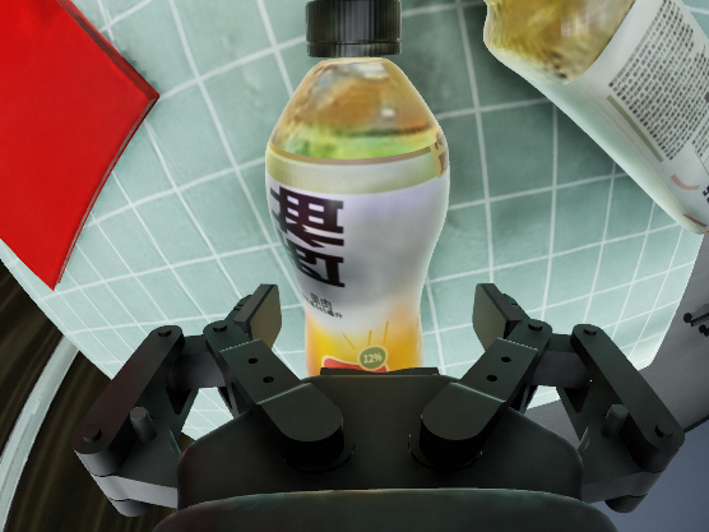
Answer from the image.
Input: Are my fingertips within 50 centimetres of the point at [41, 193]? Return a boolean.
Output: true
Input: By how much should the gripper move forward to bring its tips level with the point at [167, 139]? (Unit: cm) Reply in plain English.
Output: The gripper's remaining advance to be level with the point at [167, 139] is 1.3 centimetres.
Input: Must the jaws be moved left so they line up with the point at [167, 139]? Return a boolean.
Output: true
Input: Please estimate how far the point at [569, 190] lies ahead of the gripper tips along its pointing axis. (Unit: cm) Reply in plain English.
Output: Looking down the gripper's axis, the fingertips are behind the point at [569, 190] by 2.6 centimetres.
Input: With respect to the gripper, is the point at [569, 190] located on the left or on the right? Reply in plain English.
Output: Aligning the TCP with the point at [569, 190] requires a shift to the right.
